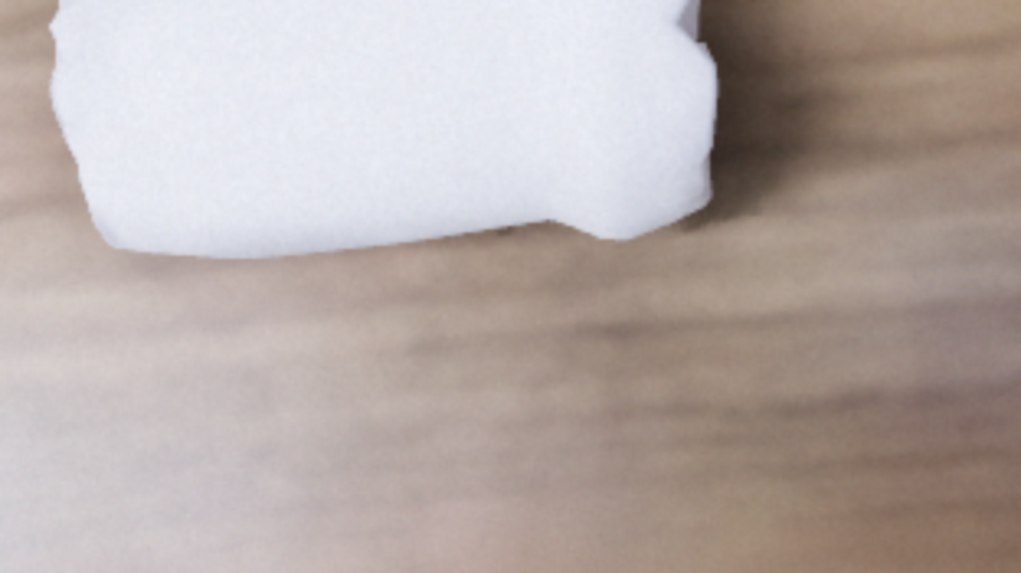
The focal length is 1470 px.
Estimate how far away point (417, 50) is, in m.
0.12
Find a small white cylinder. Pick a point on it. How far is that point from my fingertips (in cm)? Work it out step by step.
Where the fingertips would meet: at (462, 345), depth ≈ 8.7 cm
Small white cylinder: at (214, 106), depth ≈ 12.3 cm
Ahead = object depth - fingertip depth = 12.3 - 8.7 = 3.6 cm
Right of the fingertips ≈ -2.4 cm
Down from the fingertips ≈ -1.8 cm
Total distance = √(ahead² + right² + down²) = √(3.6² + (-2.4)² + (-1.8)²) = 4.7 cm
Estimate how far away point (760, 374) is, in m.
0.15
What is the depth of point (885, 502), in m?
0.15
